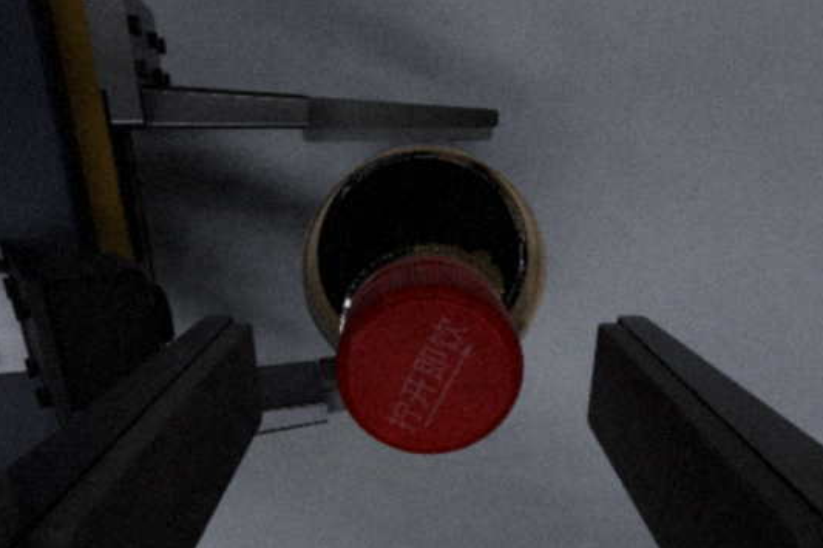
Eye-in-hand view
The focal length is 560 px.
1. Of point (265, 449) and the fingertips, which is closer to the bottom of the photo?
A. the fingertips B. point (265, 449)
B. point (265, 449)
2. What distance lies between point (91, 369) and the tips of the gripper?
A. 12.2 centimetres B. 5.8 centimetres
B. 5.8 centimetres
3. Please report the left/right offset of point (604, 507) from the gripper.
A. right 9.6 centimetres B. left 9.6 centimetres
A. right 9.6 centimetres
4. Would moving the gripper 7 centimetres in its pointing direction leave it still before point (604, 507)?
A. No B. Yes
B. Yes
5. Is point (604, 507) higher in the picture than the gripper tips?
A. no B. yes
A. no
